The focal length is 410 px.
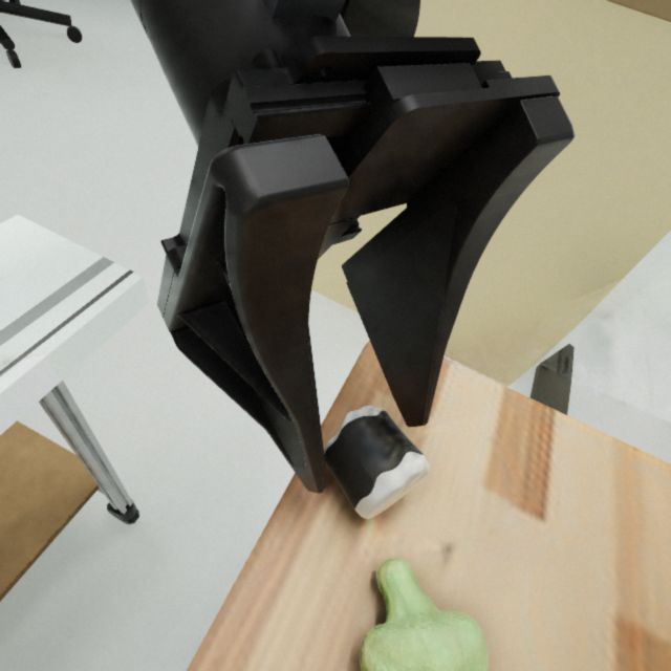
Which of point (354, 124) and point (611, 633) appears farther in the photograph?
point (611, 633)

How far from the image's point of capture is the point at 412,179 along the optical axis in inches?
4.83

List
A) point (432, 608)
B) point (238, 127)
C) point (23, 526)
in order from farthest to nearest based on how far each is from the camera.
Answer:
point (23, 526), point (432, 608), point (238, 127)

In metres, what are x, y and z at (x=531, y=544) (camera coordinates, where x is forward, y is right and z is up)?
(0.172, 0.081, -0.087)

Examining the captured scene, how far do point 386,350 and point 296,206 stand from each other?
0.377 ft

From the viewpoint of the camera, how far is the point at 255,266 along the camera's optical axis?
3.08 inches

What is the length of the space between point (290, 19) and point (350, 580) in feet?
0.578

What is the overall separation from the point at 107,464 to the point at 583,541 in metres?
0.526

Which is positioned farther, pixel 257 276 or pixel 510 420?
pixel 510 420

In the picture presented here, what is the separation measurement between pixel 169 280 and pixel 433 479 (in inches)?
5.37

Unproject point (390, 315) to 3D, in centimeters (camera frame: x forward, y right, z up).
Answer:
(16.7, 2.2, 0.8)

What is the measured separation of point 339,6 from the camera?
10.9cm

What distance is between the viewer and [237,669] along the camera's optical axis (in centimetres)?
13.0

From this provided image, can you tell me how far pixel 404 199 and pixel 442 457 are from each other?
116 mm

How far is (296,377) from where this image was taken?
11.3cm

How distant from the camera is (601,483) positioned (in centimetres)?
19.7

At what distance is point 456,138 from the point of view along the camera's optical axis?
0.107 m

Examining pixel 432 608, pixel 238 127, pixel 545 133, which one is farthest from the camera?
pixel 432 608

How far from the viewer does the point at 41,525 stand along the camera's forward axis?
20.58 inches

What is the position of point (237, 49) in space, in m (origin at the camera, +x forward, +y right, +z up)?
(0.103, -0.024, 0.071)

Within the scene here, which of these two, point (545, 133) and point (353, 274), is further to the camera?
point (353, 274)

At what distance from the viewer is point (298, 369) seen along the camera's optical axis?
11.2cm

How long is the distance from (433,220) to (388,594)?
0.414 ft
